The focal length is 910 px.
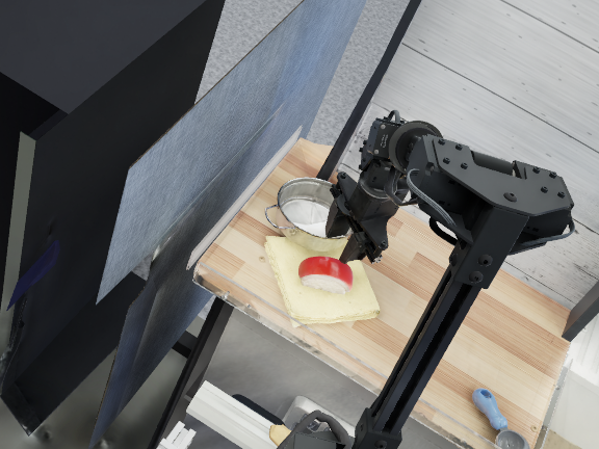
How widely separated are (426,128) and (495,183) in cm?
21.3

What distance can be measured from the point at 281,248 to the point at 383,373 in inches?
6.93

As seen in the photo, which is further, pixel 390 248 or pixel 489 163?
pixel 390 248

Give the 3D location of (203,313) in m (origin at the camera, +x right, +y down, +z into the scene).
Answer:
(-0.176, 0.163, 1.666)

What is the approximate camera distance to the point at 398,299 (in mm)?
1022

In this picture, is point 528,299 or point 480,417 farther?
point 528,299

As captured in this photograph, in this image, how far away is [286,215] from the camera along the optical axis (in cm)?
104.5

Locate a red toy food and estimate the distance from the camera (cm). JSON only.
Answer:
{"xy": [309, 268], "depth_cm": 96.7}

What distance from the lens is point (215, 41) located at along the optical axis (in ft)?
7.140

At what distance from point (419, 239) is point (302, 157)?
6.87 inches

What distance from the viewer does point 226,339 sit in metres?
1.041

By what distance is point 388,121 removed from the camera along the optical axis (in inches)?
31.03

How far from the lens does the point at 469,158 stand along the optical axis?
0.592 metres

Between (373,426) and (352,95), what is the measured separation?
1603 mm

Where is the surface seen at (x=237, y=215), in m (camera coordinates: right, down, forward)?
(-0.070, -0.010, 1.028)

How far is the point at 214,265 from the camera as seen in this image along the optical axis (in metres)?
0.973

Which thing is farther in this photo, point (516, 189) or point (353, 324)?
point (353, 324)

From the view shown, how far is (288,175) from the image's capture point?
3.591ft

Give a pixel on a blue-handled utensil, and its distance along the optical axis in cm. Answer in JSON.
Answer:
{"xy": [491, 412], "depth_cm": 94.3}
